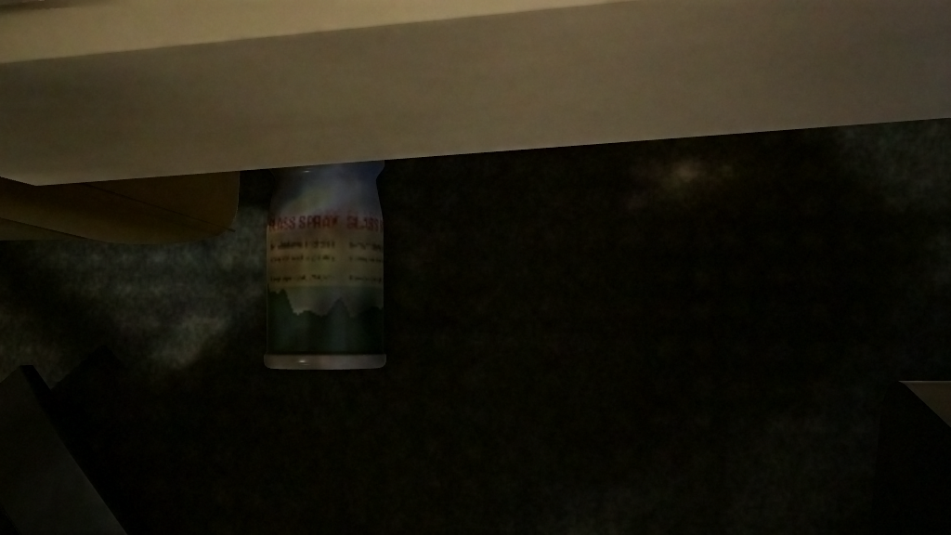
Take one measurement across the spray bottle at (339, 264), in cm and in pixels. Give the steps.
Physical size ≈ 8.1 cm
Opposite edges: (266, 265), (383, 264)
Apparent size = √((383 − 266)² + (265 − 264)²) = 117 px
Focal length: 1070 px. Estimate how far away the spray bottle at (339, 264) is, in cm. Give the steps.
Distance = focal length × physical size / apparent size = 1070 × 8.1 / 117 = 74.1 cm
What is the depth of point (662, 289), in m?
0.759
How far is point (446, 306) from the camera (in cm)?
78.8
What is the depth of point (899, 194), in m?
0.733
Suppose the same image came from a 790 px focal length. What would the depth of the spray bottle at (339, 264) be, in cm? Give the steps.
Distance = focal length × physical size / apparent size = 790 × 8.1 / 117 = 54.7 cm
